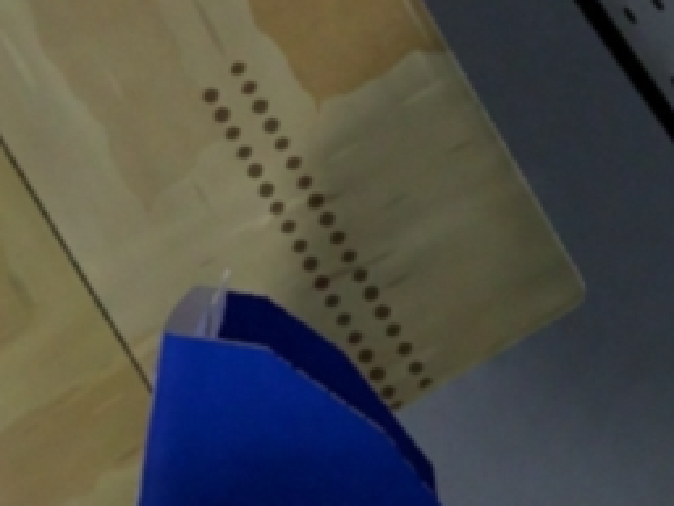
* **distance camera to the spot at pixel x=82, y=38:** 204 mm
* **the spot at pixel x=344, y=153 depth from viewpoint:** 208 mm
* **measured depth of the spot at pixel x=11, y=85:** 204 mm
* **measured depth of the spot at pixel x=171, y=56:** 205 mm
* **the spot at pixel x=321, y=174 z-depth:** 208 mm
